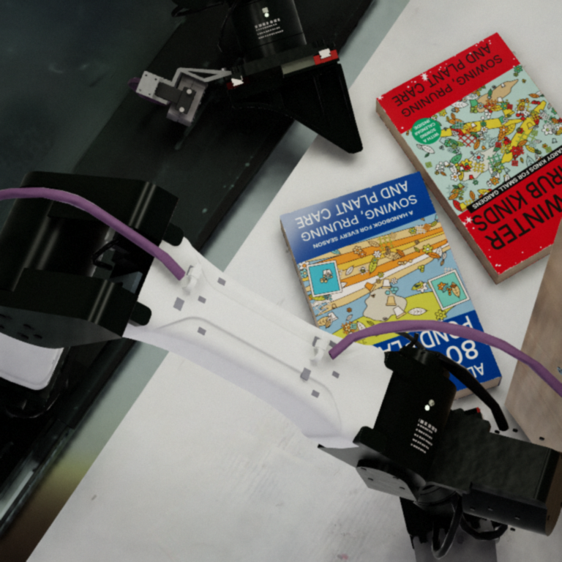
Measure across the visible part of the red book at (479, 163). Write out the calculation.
Actual size ≈ 13.4 cm
Edges: (434, 195), (556, 111)
Size in the image = √((556 − 434)² + (195 − 111)²) = 148 px
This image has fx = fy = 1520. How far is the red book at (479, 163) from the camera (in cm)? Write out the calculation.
Distance = focal length × actual size ÷ size in the image = 1520 × 13.4 ÷ 148 = 137.6 cm
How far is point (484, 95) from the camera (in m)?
1.358
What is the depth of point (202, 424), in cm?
128.7
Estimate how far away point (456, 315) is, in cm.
128.3
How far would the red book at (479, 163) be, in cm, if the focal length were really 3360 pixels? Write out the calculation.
Distance = focal length × actual size ÷ size in the image = 3360 × 13.4 ÷ 148 = 304.2 cm
